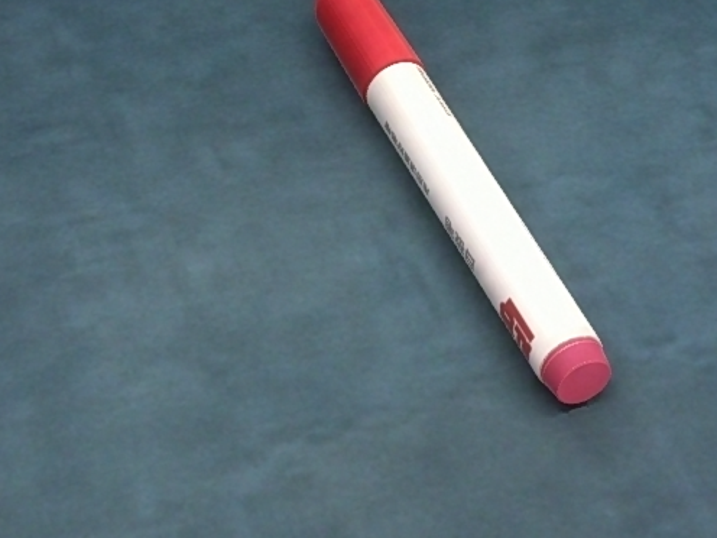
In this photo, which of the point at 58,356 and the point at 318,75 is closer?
the point at 58,356

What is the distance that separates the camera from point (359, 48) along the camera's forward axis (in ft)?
1.842

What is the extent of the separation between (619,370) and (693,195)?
58 mm

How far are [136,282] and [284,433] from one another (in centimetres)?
5.8

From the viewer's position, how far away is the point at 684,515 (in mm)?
481

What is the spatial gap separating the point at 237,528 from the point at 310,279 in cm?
7.2

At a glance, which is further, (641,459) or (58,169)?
(58,169)

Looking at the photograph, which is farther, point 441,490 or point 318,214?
point 318,214

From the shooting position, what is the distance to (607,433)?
496 millimetres

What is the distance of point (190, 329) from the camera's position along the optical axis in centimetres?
52.3

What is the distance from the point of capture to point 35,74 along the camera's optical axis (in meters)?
0.584

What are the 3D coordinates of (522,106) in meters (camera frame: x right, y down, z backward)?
(0.041, -0.040, -0.567)

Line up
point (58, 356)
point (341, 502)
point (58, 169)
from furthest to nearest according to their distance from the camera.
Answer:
point (58, 169) > point (58, 356) > point (341, 502)

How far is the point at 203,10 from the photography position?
0.597 meters

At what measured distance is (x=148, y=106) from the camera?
0.574m

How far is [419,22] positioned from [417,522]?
6.28 inches

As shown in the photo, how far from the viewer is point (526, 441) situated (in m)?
0.496

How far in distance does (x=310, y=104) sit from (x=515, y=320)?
98 mm

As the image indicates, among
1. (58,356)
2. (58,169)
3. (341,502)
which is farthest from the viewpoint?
(58,169)

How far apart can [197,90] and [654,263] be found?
127mm

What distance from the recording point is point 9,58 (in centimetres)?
58.8

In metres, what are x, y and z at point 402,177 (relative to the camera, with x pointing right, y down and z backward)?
(0.011, -0.022, -0.553)

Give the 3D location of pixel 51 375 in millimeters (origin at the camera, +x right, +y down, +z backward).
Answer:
(-69, 24, -515)
